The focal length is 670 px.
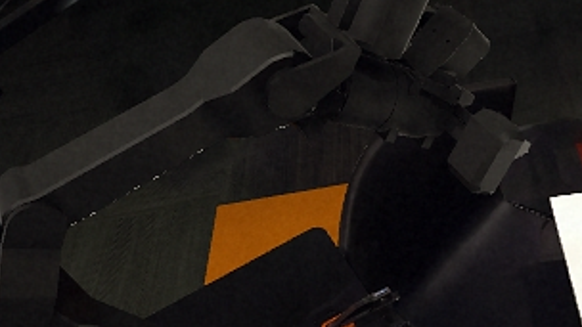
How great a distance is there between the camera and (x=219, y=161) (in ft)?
8.27

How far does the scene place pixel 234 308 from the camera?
0.97m

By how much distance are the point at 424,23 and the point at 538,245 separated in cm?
85.8

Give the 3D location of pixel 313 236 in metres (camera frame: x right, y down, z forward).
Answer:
(0.034, 0.110, 1.023)

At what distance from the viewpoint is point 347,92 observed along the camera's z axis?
507 millimetres

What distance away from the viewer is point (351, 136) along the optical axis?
2406mm

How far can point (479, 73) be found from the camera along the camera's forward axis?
244.6 centimetres

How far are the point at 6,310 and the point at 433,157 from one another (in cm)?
88.6

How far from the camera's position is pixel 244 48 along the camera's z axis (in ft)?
1.58

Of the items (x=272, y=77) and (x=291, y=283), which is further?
(x=291, y=283)

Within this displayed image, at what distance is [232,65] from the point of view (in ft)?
1.57

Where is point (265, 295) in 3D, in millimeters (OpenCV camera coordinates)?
(-35, 189, 971)

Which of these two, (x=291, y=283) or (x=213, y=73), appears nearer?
(x=213, y=73)

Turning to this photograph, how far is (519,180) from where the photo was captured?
2.03 metres

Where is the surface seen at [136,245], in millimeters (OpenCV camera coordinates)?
(-496, 275, 2335)

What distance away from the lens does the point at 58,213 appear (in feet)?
1.55

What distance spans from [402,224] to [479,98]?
27.3 cm

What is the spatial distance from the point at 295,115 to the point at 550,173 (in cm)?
172.7

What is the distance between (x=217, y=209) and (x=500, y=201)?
1185 mm

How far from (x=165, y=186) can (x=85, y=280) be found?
42.1cm
